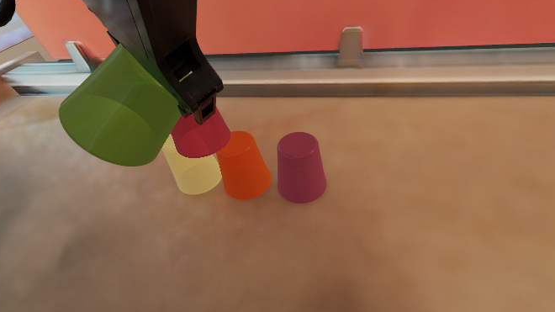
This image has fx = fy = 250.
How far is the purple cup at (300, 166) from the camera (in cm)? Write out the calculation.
Physical span ≈ 10.0 cm
Edges: (300, 132), (302, 203)
Span in the image = √((302 − 300)² + (203 − 132)²) = 71 px
Depth = focal length × physical span ÷ span in the image = 250 × 10.0 ÷ 71 = 35.2 cm
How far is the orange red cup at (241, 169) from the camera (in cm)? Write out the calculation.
Physical span ≈ 9.0 cm
Edges: (228, 141), (254, 197)
Span in the image = √((254 − 228)² + (197 − 141)²) = 62 px
Depth = focal length × physical span ÷ span in the image = 250 × 9.0 ÷ 62 = 36.3 cm
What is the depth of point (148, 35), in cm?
9.5
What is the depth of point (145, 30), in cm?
9.3
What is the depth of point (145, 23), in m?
0.088
